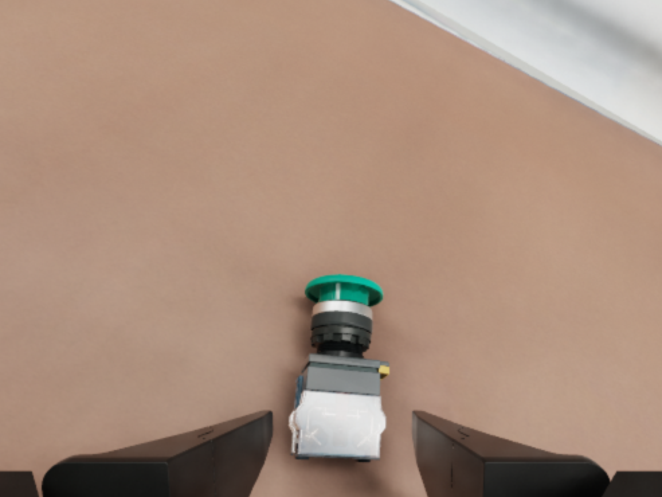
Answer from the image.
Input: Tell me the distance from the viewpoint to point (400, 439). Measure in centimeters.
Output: 18.8 centimeters
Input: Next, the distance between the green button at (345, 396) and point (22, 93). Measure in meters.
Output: 0.252 meters
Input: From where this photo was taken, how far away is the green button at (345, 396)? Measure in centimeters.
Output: 16.4 centimeters
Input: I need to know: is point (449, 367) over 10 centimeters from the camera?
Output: yes
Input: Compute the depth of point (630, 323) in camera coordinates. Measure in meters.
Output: 0.249 meters
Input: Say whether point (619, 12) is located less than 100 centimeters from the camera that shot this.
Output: yes
